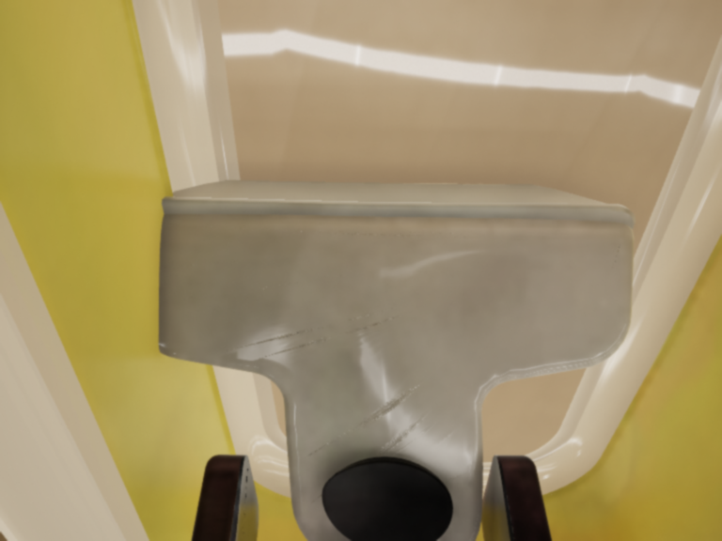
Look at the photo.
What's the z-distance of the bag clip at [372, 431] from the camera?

Around 10.7 cm.

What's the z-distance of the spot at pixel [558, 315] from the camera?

Around 10.6 cm.

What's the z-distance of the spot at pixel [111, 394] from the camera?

Around 9.1 cm.

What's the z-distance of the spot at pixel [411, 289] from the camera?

Around 10.4 cm.

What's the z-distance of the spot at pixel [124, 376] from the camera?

Around 9.5 cm.

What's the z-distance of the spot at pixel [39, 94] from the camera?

Around 6.8 cm.

